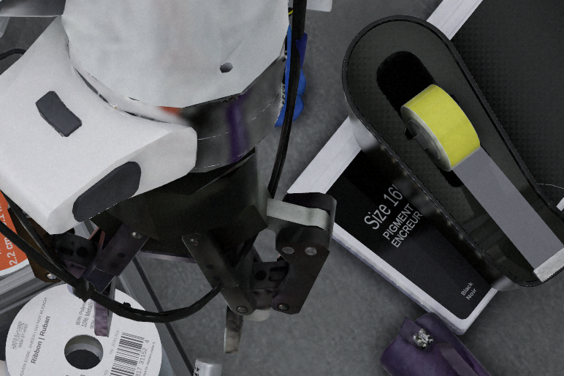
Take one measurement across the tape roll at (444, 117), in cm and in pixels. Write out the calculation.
Physical span ~ 4.1 cm
Edges: (415, 95), (464, 157)
Span in the image = sqrt((464 - 415)**2 + (157 - 95)**2) = 79 px
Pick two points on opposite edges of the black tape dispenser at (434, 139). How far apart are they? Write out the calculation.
Physical span ~ 15.8 cm
Edges: (362, 28), (531, 286)
Span in the image = sqrt((531 - 362)**2 + (286 - 28)**2) = 308 px
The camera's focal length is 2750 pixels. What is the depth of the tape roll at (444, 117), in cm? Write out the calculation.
Depth = focal length * physical span / span in the image = 2750 * 4.1 / 79 = 142.7 cm
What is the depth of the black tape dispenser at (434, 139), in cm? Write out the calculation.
Depth = focal length * physical span / span in the image = 2750 * 15.8 / 308 = 141.1 cm
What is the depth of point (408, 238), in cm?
145.6
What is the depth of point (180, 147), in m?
1.065
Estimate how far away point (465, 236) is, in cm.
141.1
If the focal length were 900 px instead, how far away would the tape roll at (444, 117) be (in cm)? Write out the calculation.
Depth = focal length * physical span / span in the image = 900 * 4.1 / 79 = 46.7 cm
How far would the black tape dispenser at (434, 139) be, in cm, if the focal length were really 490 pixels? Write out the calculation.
Depth = focal length * physical span / span in the image = 490 * 15.8 / 308 = 25.1 cm
